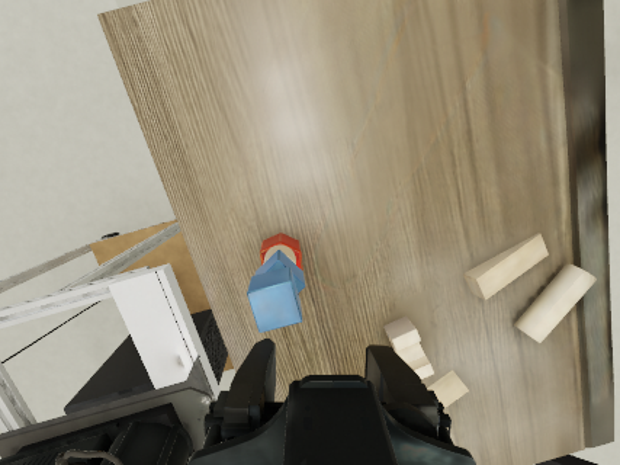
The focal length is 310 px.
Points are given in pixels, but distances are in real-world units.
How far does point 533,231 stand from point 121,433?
0.503 m

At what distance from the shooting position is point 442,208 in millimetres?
327

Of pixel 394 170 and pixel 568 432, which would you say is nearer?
pixel 394 170

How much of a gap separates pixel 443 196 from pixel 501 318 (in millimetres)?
168

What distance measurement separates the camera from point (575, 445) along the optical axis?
41.8cm

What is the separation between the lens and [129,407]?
1.137 ft

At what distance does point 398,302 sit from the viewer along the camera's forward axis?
34.8 cm

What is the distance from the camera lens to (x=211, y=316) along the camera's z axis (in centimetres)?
88.5

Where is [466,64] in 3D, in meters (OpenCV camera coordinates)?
(0.151, -0.161, 0.296)

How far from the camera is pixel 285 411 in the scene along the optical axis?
102 millimetres

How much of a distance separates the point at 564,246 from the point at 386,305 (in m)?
0.211

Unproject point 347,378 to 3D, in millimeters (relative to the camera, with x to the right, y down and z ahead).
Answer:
(12, 48, 101)

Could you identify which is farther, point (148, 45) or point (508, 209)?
point (508, 209)

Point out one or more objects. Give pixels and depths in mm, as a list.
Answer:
- wooden cylinder (537,326): 338 mm
- red hexagonal block (283,241): 286 mm
- blue cube (270,313): 198 mm
- wooden block (532,252): 340 mm

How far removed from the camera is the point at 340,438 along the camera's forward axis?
8.2 centimetres

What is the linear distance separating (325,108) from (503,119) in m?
0.180

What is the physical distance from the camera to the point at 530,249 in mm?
339

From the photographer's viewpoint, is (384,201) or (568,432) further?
(568,432)
